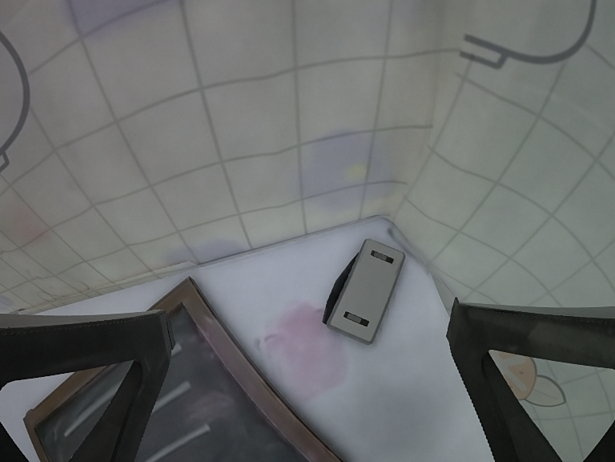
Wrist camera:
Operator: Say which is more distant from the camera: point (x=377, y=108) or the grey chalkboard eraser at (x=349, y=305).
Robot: grey chalkboard eraser at (x=349, y=305)
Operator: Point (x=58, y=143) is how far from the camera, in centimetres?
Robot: 15
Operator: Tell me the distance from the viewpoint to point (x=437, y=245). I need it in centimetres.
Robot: 29
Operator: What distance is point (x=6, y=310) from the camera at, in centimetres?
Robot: 28
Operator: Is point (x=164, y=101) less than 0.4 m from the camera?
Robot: yes
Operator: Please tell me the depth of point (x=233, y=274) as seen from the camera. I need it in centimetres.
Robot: 32
